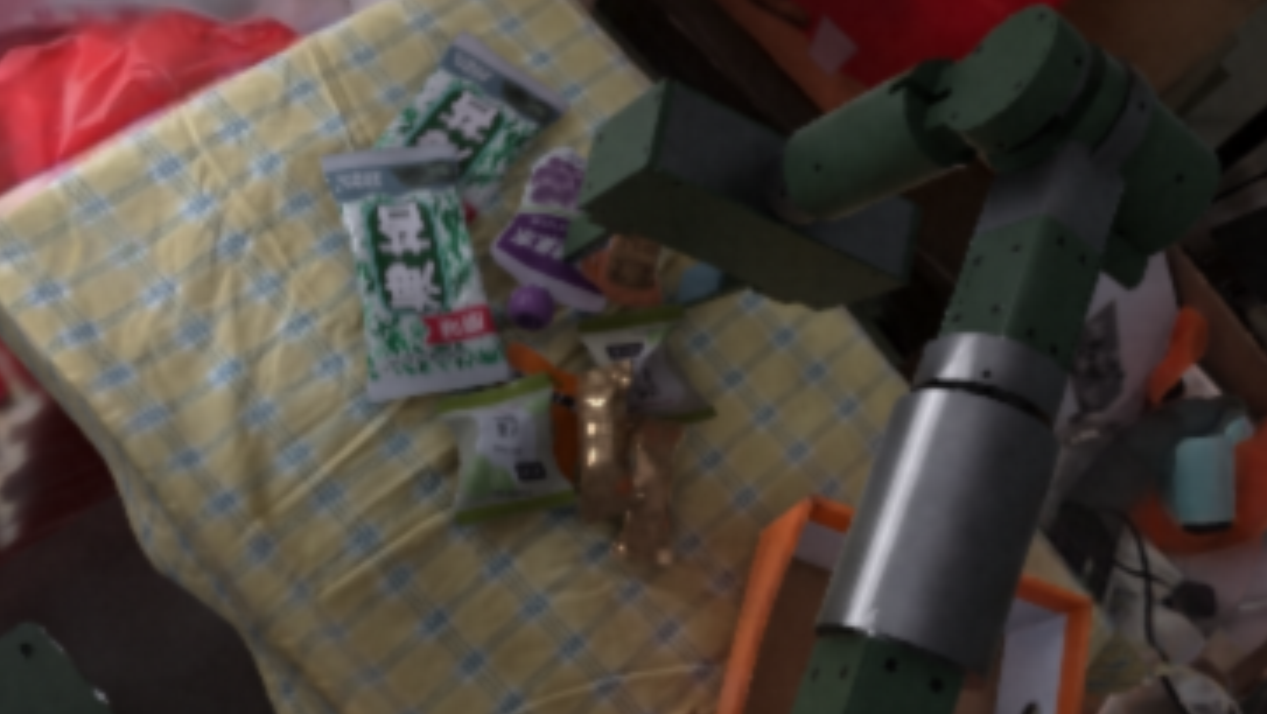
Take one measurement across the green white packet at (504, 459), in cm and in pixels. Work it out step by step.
Real size ≈ 7.4 cm
Edge pixels: (489, 389), (516, 514)
Apparent size = √((516 - 489)² + (514 - 389)²) = 128 px
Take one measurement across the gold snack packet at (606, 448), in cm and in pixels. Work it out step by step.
Real size ≈ 8.7 cm
Edge pixels: (600, 368), (612, 517)
Apparent size = √((612 - 600)² + (517 - 368)²) = 149 px
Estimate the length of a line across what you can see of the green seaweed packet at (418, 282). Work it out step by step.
Real size ≈ 14.9 cm
Edge pixels: (391, 147), (441, 391)
Apparent size = √((441 - 391)² + (391 - 147)²) = 249 px
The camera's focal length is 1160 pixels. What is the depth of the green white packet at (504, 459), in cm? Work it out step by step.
Distance = focal length × real size / apparent size = 1160 × 7.4 / 128 = 67.1 cm
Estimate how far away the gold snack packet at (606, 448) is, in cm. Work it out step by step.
Distance = focal length × real size / apparent size = 1160 × 8.7 / 149 = 67.7 cm
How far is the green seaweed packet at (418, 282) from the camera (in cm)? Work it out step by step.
Distance = focal length × real size / apparent size = 1160 × 14.9 / 249 = 69.4 cm
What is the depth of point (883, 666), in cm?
36.9
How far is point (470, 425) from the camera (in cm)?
63.0
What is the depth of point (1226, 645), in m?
1.050
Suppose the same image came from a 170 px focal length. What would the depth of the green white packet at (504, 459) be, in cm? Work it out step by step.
Distance = focal length × real size / apparent size = 170 × 7.4 / 128 = 9.8 cm
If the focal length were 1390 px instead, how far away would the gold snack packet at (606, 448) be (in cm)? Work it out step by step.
Distance = focal length × real size / apparent size = 1390 × 8.7 / 149 = 81.2 cm
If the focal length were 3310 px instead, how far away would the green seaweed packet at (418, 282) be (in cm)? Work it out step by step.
Distance = focal length × real size / apparent size = 3310 × 14.9 / 249 = 198.1 cm
